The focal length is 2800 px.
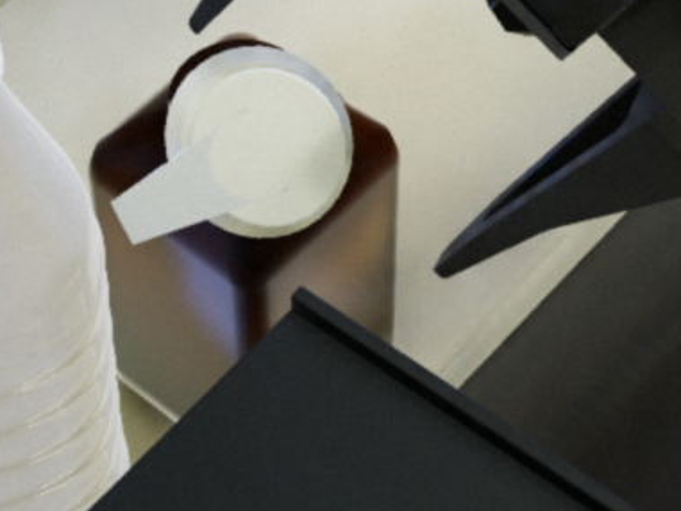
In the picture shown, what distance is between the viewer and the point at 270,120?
22.57 inches

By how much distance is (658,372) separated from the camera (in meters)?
1.001

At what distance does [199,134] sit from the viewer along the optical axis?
573 millimetres

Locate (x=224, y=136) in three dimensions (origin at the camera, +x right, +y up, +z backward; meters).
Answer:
(-0.024, 0.024, -0.573)

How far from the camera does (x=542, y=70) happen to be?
827mm

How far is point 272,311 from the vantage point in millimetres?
681

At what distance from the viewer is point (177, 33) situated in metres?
0.835

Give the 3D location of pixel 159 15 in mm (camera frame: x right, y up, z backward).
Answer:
(-54, 72, -839)

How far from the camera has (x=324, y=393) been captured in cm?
46.3

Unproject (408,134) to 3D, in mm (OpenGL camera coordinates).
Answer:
(20, 35, -813)

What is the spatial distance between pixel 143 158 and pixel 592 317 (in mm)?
261

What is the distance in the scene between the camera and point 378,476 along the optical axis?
0.454 metres

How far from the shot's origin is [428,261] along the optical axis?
2.584ft
